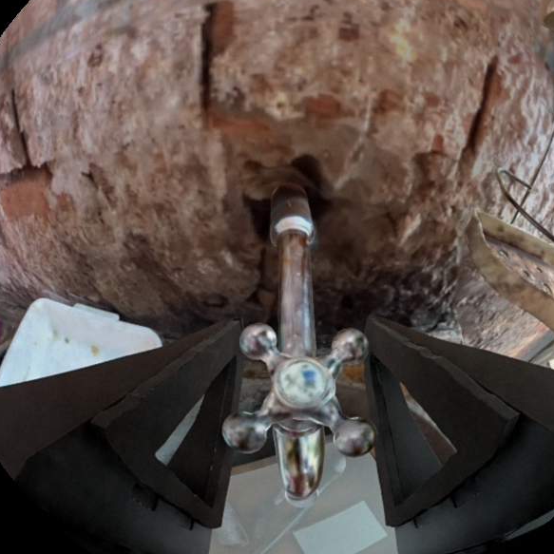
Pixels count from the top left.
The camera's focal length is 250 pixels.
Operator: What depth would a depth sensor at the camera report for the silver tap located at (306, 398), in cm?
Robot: 6.1 centimeters
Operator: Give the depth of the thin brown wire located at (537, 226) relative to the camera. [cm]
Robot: 9.9 centimeters
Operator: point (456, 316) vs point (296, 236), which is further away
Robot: point (456, 316)
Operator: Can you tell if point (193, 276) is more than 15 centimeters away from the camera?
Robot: yep
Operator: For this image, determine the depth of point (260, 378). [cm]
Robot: 32.0 centimeters
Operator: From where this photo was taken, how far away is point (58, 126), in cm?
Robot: 13.0 centimeters
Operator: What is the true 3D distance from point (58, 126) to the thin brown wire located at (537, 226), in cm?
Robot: 37.0 centimeters
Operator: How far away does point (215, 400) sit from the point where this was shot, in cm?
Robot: 6.8 centimeters
